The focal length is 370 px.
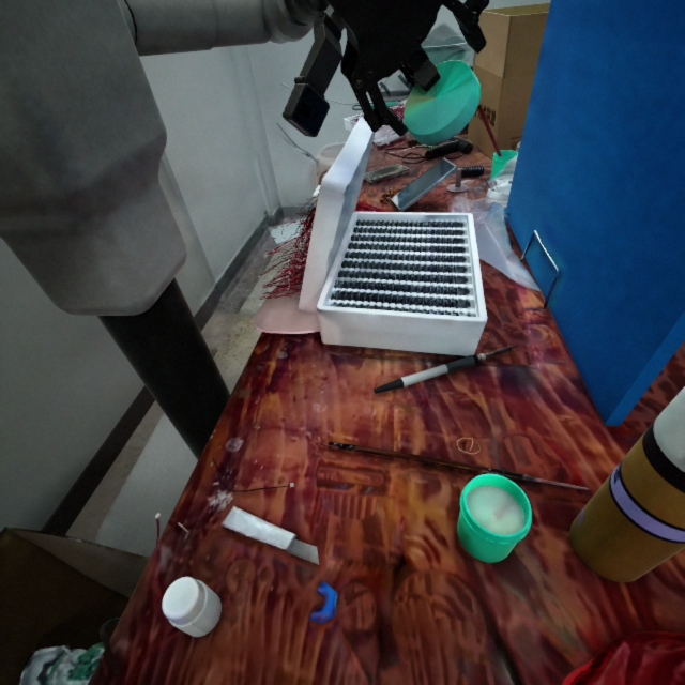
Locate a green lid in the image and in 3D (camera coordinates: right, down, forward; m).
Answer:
(429, 119), at (0.075, -0.193, 0.322)

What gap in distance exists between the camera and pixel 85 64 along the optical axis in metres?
0.384

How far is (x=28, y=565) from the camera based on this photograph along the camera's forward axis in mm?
695

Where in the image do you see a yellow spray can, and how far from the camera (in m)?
(625,534), 0.304 m

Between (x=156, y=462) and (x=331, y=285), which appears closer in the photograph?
(x=331, y=285)

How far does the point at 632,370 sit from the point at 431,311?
25.3 cm

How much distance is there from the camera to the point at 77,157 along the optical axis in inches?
14.77

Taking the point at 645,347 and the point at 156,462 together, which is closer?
the point at 645,347

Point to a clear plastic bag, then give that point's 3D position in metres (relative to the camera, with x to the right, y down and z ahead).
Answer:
[491, 231], at (0.307, -0.228, 0.768)

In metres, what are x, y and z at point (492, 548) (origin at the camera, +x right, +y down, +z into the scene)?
(0.140, 0.192, 0.348)

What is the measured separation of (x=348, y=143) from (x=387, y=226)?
0.194 m

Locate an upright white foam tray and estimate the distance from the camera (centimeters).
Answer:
(328, 224), 55.4 centimeters

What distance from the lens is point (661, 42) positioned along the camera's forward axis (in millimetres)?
377

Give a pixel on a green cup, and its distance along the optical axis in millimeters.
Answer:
[496,504], 369 millimeters

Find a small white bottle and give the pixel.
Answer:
[214, 603]

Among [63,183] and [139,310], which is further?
[139,310]

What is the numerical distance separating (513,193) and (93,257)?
82.6 centimetres

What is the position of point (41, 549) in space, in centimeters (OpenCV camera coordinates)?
(-57.8, 39.8, 71.7)

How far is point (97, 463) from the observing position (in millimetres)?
1250

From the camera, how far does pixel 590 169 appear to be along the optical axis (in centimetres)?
51.3

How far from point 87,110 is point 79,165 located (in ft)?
0.201

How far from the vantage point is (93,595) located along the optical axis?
0.849 m

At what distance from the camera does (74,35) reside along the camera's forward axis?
0.371 m
